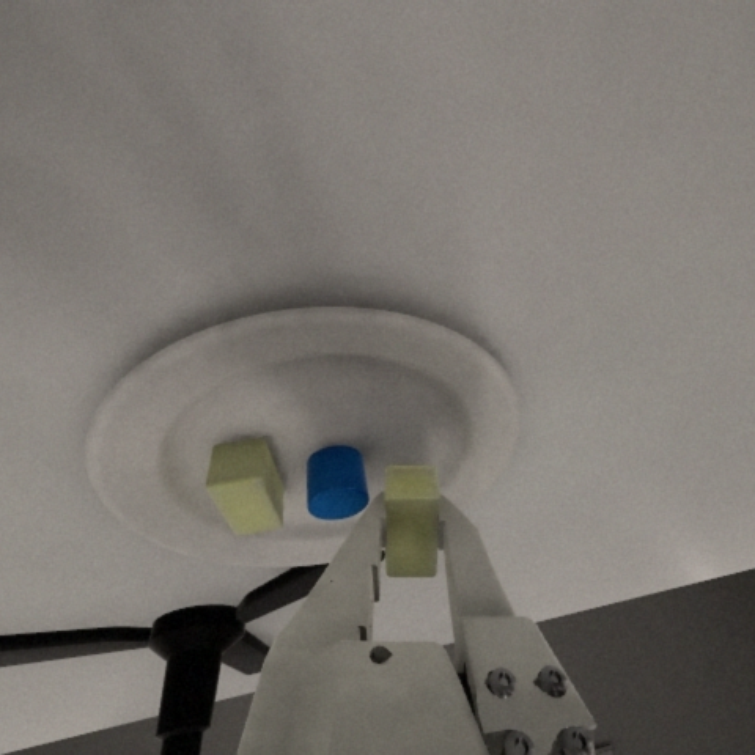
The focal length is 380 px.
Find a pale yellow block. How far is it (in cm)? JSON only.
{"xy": [420, 491], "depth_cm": 13.6}
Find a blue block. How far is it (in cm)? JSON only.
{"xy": [338, 482], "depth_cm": 15.1}
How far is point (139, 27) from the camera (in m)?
0.072
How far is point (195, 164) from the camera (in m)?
0.088
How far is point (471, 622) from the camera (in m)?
0.086
